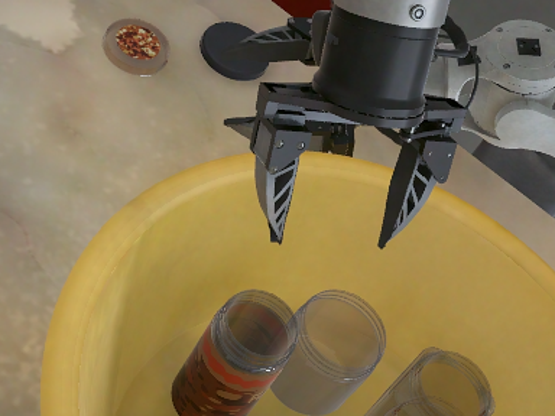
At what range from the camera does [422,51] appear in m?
0.795

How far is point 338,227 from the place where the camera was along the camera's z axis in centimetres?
103.8

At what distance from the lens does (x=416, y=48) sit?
790 mm

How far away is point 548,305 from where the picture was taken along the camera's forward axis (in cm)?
102.0

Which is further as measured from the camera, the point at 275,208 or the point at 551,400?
the point at 551,400

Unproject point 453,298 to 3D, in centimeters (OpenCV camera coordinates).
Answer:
(14.9, 7.6, 105.7)

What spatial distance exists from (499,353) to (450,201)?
0.135 meters

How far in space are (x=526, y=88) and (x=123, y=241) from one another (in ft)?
1.290

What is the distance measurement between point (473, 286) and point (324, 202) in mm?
146

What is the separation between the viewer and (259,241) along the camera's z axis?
40.22 inches

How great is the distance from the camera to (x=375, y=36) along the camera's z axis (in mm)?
782

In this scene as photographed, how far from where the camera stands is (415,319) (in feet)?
3.527

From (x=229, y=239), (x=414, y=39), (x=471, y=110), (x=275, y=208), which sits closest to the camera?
(x=414, y=39)

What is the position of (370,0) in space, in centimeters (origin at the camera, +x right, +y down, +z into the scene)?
(5.8, -12.8, 77.3)

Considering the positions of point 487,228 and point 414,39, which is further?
point 487,228

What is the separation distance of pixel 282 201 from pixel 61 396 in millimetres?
194

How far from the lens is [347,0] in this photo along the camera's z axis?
2.572 feet

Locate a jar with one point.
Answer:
(247, 331)
